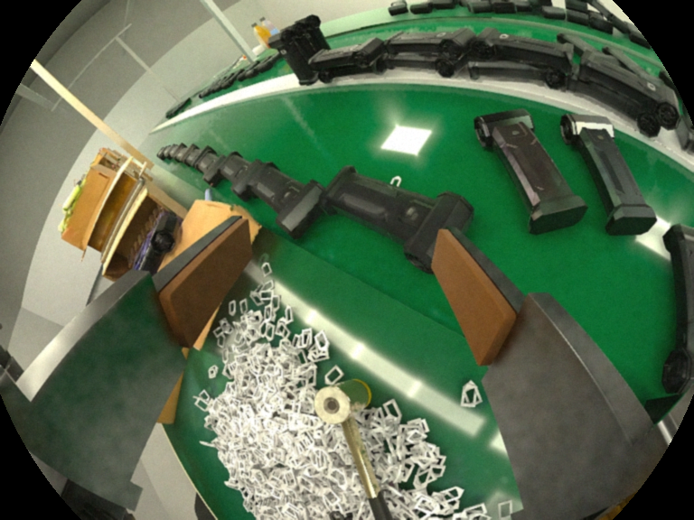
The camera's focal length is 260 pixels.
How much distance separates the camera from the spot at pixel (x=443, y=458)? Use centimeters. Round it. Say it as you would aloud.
fourteen centimetres
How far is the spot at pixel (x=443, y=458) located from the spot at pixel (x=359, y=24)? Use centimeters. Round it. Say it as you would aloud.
one hundred seventeen centimetres
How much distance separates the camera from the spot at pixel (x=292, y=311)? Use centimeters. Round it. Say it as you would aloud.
twenty-four centimetres
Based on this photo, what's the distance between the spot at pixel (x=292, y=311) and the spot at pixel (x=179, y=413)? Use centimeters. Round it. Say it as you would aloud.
twenty-four centimetres
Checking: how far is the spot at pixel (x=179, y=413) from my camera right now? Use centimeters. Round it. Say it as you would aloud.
twenty-six centimetres
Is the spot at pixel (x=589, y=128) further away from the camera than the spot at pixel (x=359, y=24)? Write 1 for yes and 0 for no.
0
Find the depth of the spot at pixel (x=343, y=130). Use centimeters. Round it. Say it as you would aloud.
thirty-eight centimetres
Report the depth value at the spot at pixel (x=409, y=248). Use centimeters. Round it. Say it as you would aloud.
twenty-one centimetres
